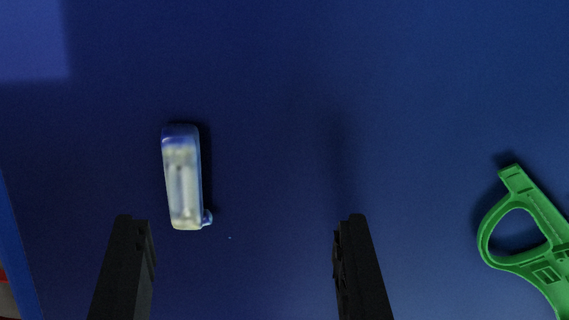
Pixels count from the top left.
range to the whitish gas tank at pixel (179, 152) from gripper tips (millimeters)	89
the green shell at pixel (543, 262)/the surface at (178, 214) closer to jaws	surface at (178, 214)
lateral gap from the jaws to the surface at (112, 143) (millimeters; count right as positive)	-52
